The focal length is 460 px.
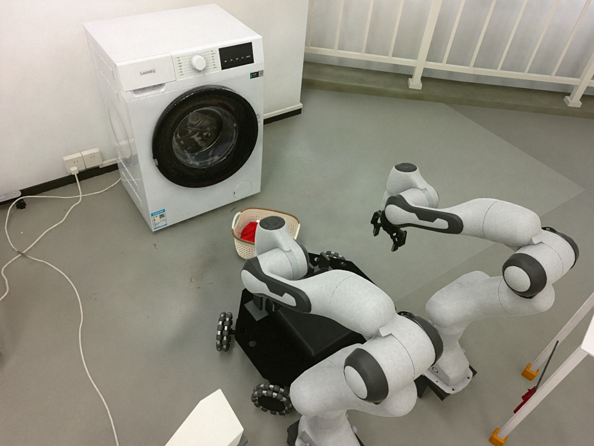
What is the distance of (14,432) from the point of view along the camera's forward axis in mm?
1500

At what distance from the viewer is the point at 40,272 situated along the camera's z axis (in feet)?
6.47

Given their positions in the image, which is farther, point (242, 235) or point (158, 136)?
point (242, 235)

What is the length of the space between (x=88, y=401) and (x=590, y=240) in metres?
2.45

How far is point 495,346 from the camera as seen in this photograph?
1.87 m

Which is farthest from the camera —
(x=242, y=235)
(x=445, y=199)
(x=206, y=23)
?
(x=445, y=199)

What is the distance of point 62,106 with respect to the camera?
2140 millimetres

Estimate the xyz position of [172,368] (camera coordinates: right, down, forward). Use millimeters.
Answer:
(-464, 544, 1700)

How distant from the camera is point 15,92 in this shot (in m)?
1.99

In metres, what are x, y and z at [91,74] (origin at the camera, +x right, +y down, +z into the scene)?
(-0.961, -0.696, 2.129)

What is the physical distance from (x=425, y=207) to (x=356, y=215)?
1101 millimetres

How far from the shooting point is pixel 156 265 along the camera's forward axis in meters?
2.05

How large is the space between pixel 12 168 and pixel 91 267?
0.67 meters

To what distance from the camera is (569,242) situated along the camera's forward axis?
112.8 cm

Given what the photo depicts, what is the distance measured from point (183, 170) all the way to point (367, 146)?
130.3 centimetres

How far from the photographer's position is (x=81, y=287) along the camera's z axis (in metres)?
1.93

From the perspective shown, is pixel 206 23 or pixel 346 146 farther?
pixel 346 146
